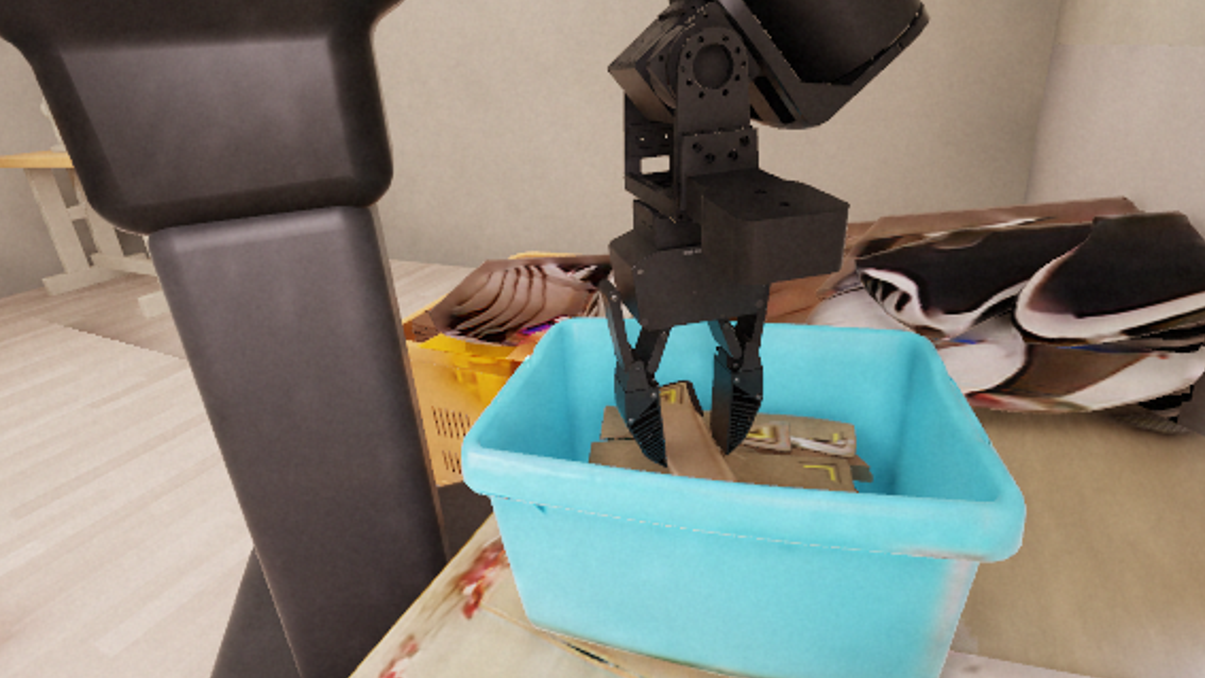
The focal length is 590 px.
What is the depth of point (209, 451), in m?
1.647
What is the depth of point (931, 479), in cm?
39.4
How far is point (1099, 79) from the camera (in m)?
1.201
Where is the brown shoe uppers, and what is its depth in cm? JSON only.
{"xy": [487, 296], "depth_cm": 111.1}
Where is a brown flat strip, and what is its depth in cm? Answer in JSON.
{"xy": [836, 436], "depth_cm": 46.4}
